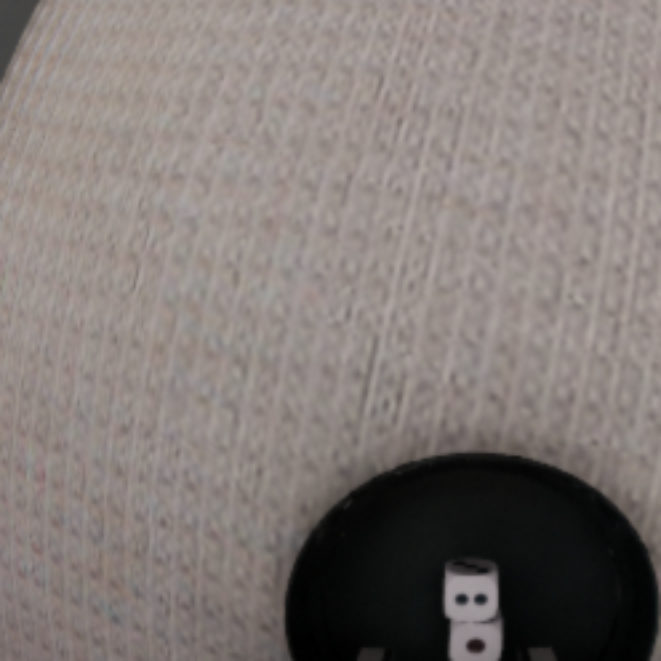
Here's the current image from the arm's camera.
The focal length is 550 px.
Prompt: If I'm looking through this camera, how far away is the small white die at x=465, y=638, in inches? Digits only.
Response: 4.1

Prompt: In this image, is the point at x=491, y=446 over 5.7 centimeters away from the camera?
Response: yes

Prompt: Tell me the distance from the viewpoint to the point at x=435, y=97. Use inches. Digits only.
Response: 5.1

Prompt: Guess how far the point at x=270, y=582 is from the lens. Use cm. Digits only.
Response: 13.0

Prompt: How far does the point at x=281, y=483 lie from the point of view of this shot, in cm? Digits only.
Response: 13.1

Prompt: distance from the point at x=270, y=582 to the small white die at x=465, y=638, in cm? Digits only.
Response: 5.1

